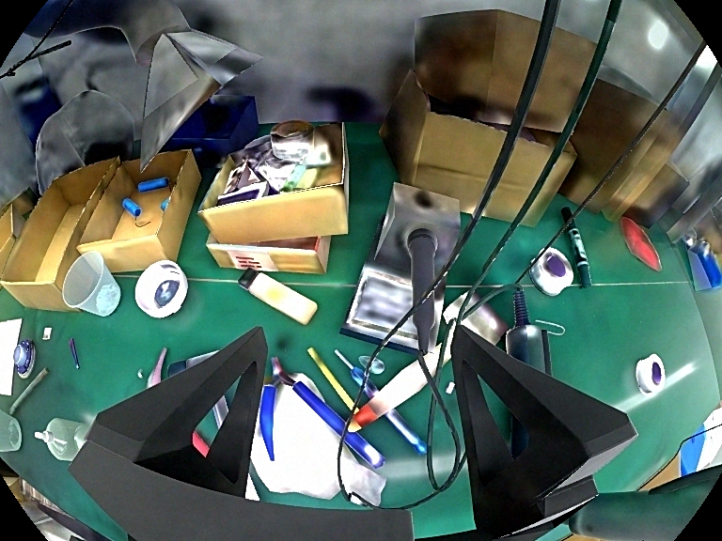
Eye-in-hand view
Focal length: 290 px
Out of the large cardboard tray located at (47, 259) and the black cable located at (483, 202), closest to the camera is the black cable.
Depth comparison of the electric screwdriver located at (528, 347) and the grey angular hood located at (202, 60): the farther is the electric screwdriver.
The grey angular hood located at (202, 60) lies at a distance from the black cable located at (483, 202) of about 10.5 inches.
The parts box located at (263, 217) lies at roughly 10.5 inches from the camera.
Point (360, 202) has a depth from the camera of 14.8 inches.
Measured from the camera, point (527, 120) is 11.7 inches away.
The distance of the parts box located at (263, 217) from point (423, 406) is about 9.5 inches.
